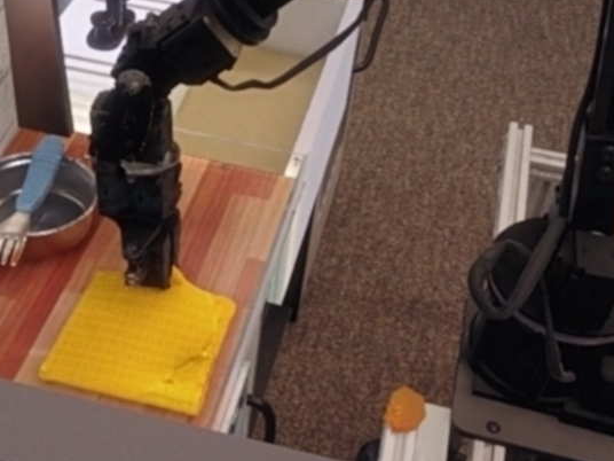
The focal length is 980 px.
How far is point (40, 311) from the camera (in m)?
0.69
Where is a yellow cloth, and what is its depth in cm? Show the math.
Location: (166, 345)
Edges: (73, 310), (214, 361)
Apparent size = √((214 − 73)² + (361 − 310)²) = 150 px
True size ≈ 10.6 cm
Depth = focal length × true size ÷ apparent size = 980 × 10.6 ÷ 150 = 69.3 cm
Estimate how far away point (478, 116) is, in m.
1.76
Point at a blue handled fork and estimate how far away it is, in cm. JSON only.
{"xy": [28, 202], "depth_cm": 71.7}
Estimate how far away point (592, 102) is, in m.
0.52
